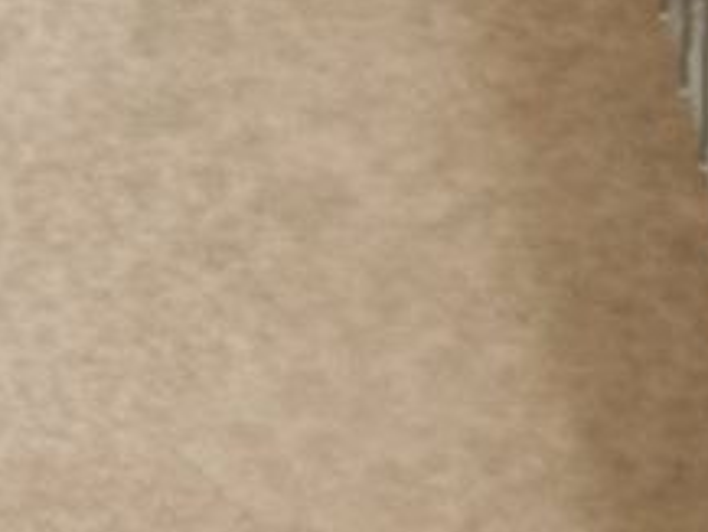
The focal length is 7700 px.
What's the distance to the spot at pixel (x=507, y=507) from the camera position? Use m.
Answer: 2.74 m
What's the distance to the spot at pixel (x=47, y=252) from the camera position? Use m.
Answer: 2.83 m
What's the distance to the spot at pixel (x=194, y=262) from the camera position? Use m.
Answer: 2.83 m
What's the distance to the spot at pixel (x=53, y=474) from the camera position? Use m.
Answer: 2.73 m
